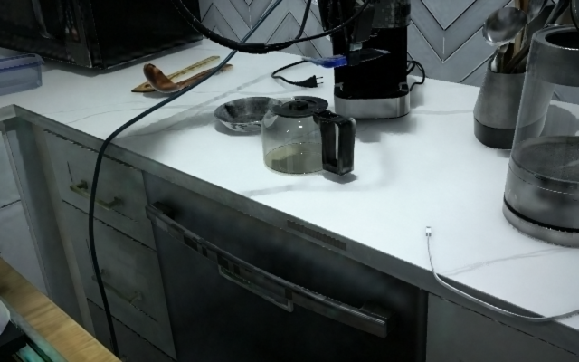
Question: Estimate depth: the blue packet @ 339,59. Reply in plain English.
Answer: 1033 mm, roughly.

Question: Which is further into the scene, the blue plastic container @ 17,84 or the metal serving spoon @ 496,27? Reply in plain English.
Answer: That's the blue plastic container.

Question: How much distance separates the camera from the blue-grey cable @ 91,228? Reply in plain English.
Answer: The blue-grey cable @ 91,228 sits about 1190 mm away.

Question: Determine whether the spot at pixel 4,132 or the glass coffee carafe @ 301,142 is closer to the camera. Reply in plain English.
Answer: That would be the glass coffee carafe @ 301,142.

Question: distance from camera to the spot at pixel 274,315? Reply in plain English.
Answer: Close to 1030 mm.

Question: The glass coffee carafe @ 301,142 from the metal serving spoon @ 496,27, distance? Reply in plain English.
Answer: About 325 mm apart.

